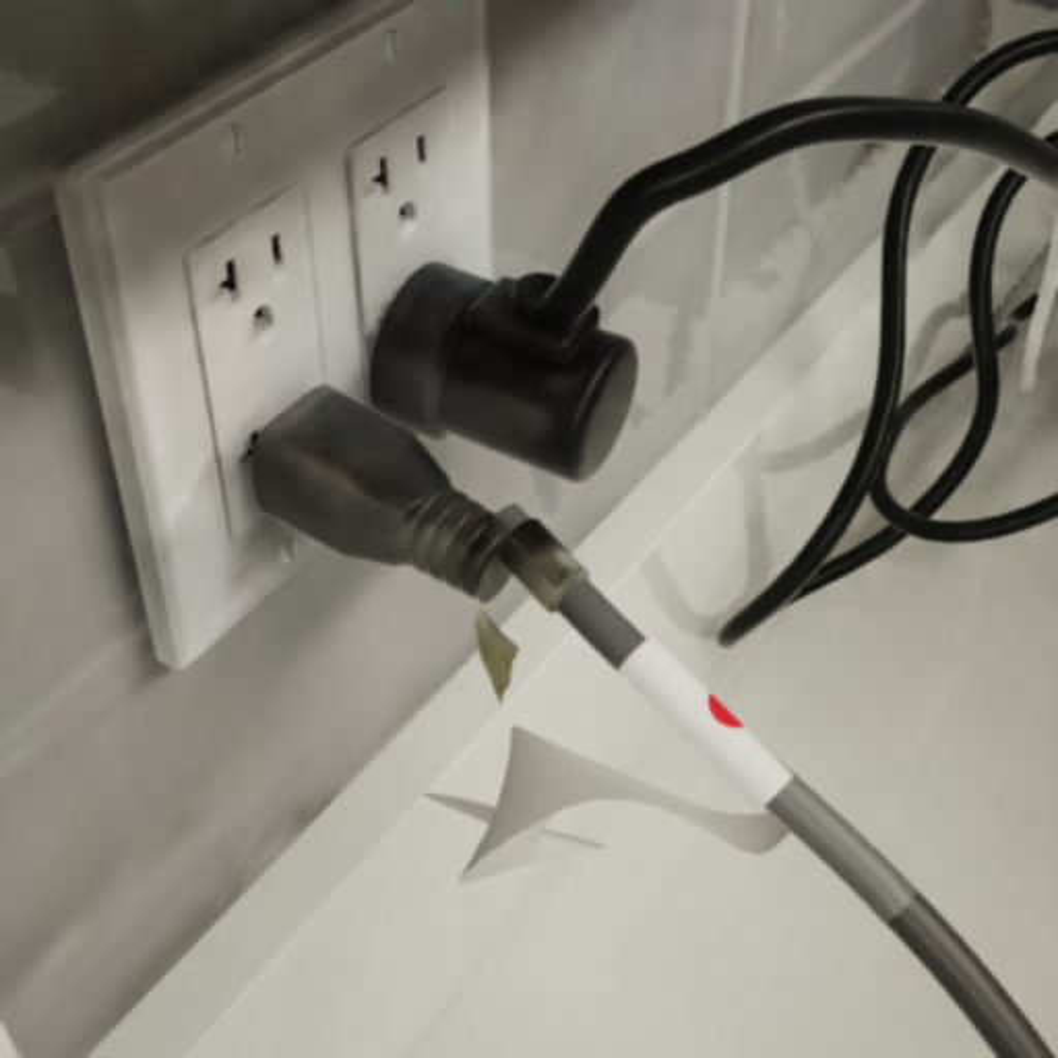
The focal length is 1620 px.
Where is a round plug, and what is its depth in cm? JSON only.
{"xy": [476, 362], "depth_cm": 33.5}
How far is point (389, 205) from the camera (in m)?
0.330
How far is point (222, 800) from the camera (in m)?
0.387
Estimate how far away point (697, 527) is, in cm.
54.9
